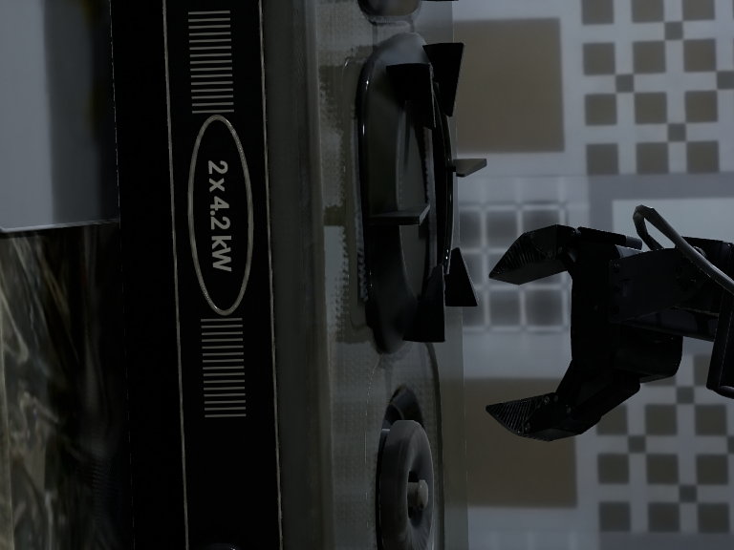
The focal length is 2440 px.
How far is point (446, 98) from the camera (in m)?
1.746
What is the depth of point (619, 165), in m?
2.006
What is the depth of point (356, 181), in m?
1.631
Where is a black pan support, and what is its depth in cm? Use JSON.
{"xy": [390, 80], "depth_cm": 165.8}
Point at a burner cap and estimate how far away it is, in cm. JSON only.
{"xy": [411, 534], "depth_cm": 173.6}
